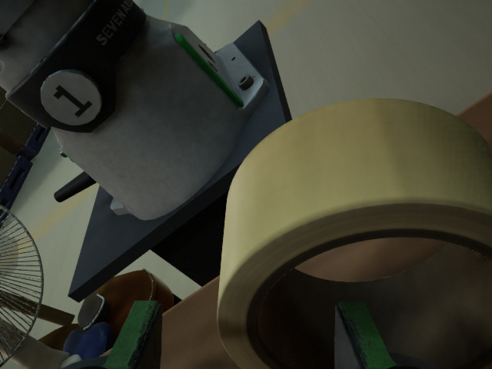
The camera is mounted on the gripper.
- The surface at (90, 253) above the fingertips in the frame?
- yes
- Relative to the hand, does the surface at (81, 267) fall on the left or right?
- left
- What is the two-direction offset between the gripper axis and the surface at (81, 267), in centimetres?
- 14.6 cm left; 8.8 cm down
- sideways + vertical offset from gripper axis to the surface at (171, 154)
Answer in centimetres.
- 5.7 cm left; 2.1 cm up
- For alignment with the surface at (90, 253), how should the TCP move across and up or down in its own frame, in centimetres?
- 14.1 cm left; 7.7 cm down
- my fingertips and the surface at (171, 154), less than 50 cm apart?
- yes
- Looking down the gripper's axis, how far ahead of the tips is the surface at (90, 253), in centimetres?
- 30.2 cm
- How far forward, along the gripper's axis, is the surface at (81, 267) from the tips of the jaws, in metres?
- 0.292 m
